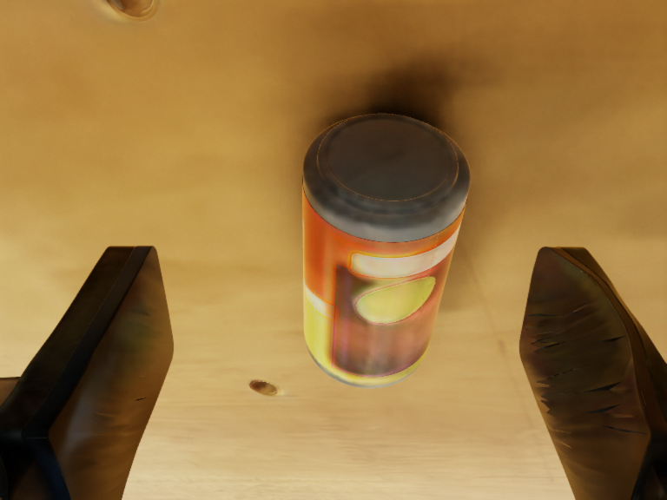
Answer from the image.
* **the surface at 506,361 / the surface at 464,199 distance:** 3 inches
* **the surface at 277,401 / the small yellow orange can at 365,253 distance:** 5 inches
* **the surface at 433,120 / the surface at 84,252 distance:** 4 inches
* **the surface at 85,451 / the surface at 467,384 distance:** 5 inches
* **farther of the small yellow orange can at 365,253 and the surface at 277,401:** the surface at 277,401
